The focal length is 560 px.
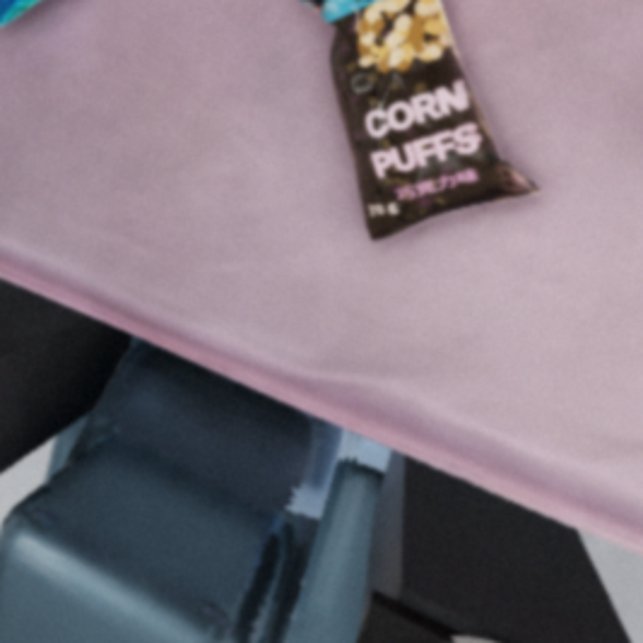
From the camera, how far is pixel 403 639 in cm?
41.9

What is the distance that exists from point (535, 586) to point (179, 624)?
0.245m

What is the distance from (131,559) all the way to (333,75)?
0.371 metres

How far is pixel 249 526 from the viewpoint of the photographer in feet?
1.750

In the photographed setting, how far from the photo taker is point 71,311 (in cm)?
63.7

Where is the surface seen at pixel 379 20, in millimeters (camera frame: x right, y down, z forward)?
(31, -174, 300)

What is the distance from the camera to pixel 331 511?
798 millimetres

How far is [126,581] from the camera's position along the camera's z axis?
0.435 m

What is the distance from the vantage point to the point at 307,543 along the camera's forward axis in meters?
0.577

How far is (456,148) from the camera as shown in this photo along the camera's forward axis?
0.317 meters

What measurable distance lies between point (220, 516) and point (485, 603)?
0.206m

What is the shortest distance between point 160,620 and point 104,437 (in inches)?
7.83

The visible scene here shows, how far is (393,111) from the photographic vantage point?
1.029ft

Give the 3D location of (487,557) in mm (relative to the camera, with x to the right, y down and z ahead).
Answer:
(103, 150, 495)

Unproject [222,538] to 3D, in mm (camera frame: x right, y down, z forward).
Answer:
(-92, 160, 506)

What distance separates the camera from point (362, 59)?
0.312 m
